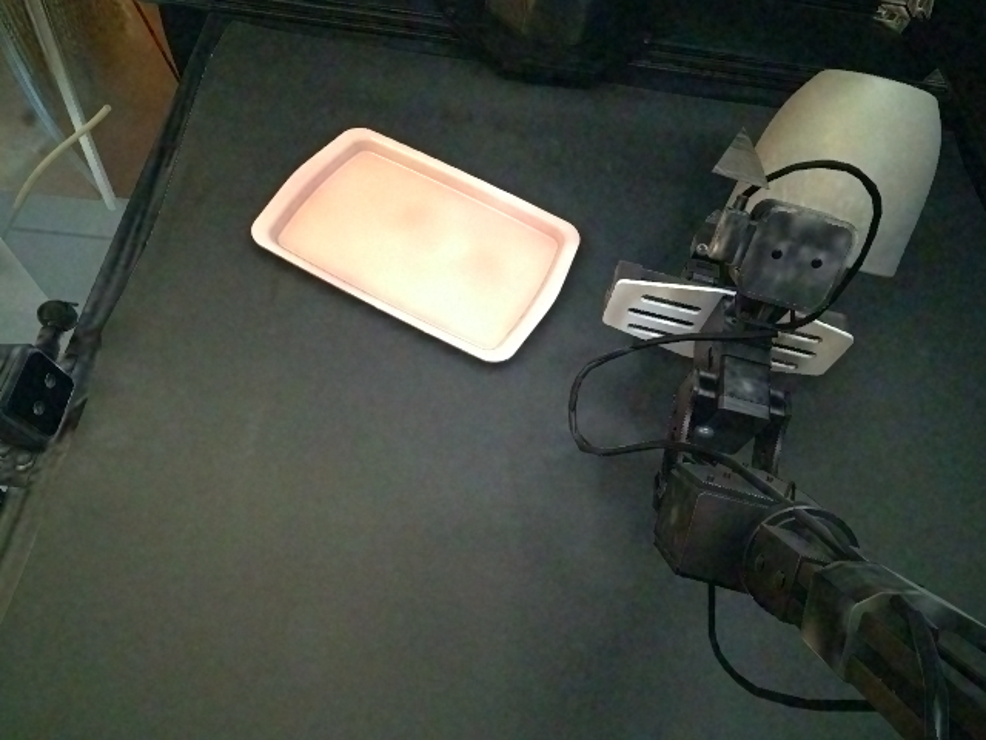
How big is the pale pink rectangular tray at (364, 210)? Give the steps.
Physical size ≈ 22.6 cm
Edge pixels: (292, 175), (551, 305)
Size in the image = sqrt((551 - 292)^2 + (305 - 175)^2) = 290 px
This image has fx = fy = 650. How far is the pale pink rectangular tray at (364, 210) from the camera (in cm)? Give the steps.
Depth = focal length * physical size / size in the image = 650 * 22.6 / 290 = 50.7 cm
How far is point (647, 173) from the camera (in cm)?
58.0
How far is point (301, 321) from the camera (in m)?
0.459
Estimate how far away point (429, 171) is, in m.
0.536
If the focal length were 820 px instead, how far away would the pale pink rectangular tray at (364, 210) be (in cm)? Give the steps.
Depth = focal length * physical size / size in the image = 820 * 22.6 / 290 = 63.9 cm
